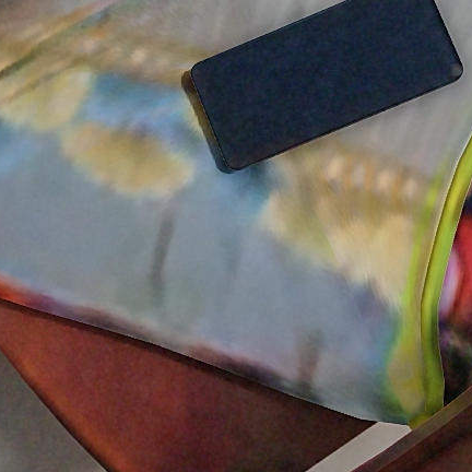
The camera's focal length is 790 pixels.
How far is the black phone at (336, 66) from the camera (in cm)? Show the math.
Real span ~ 15.4 cm
Endpoints: (208, 120), (444, 22)
Apparent span = sqrt((444 - 208)**2 + (120 - 22)**2) = 256 px
Depth = focal length * real span / apparent span = 790 * 15.4 / 256 = 47.5 cm
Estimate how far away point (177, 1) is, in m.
0.503
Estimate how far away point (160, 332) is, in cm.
49.1
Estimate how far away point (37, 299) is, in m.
0.501
